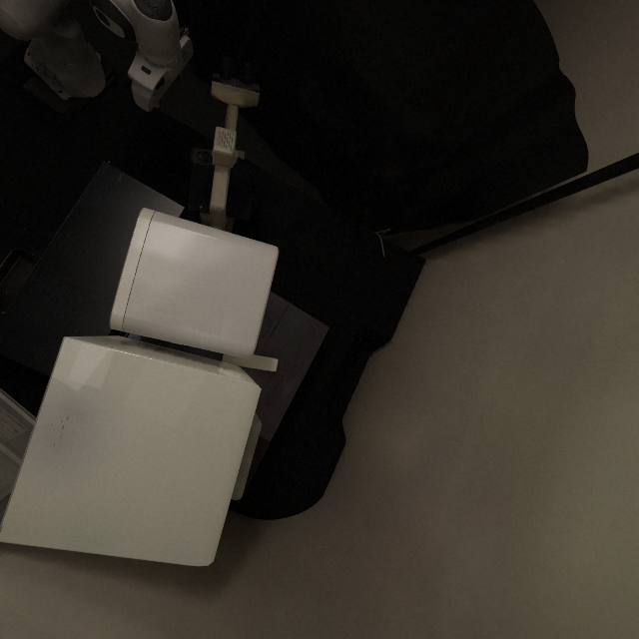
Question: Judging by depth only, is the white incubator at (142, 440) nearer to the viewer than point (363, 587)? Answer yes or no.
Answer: Yes

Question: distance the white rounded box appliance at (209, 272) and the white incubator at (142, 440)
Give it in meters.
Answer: 0.346

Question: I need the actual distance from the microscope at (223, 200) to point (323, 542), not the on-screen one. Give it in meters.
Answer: 0.997

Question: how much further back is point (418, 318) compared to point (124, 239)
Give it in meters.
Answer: 0.255

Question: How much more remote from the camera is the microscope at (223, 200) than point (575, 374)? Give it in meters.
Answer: 0.264

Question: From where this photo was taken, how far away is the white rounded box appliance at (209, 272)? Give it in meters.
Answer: 0.833

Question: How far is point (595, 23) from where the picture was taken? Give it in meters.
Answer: 1.243

